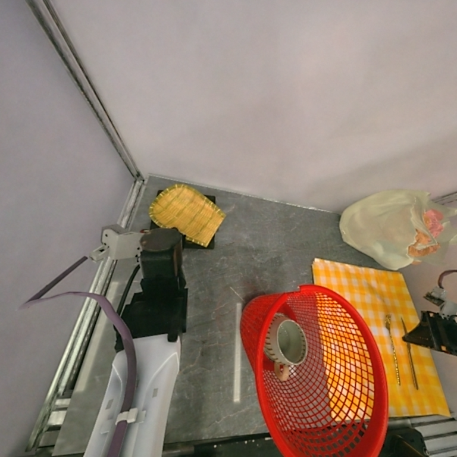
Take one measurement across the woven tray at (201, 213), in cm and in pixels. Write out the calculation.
Real size ≈ 20.9 cm
Edges: (158, 195), (215, 231)
Size in pixels = √((215 - 158)² + (231 - 195)²) = 67 px
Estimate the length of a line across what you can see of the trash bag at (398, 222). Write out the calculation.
Real size ≈ 29.7 cm
Edges: (398, 189), (398, 268)
Size in pixels = 268 - 189 = 79 px
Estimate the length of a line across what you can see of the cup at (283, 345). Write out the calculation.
Real size ≈ 10.4 cm
Edges: (267, 353), (305, 336)
Size in pixels = √((305 - 267)² + (353 - 336)²) = 42 px
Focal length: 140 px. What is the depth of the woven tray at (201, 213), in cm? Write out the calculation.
Distance from the camera = focal length · real size / size in pixels = 140 · 20.9 / 67 = 43.7 cm
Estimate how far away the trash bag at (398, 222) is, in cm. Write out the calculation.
Distance from the camera = focal length · real size / size in pixels = 140 · 29.7 / 79 = 52.6 cm
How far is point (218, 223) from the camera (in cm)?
45.4
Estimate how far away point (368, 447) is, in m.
0.211
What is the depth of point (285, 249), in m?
0.547
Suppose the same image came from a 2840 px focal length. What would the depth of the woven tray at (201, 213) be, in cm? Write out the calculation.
Distance from the camera = focal length · real size / size in pixels = 2840 · 20.9 / 67 = 885.9 cm
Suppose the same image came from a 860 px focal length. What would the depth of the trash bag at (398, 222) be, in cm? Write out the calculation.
Distance from the camera = focal length · real size / size in pixels = 860 · 29.7 / 79 = 323.3 cm
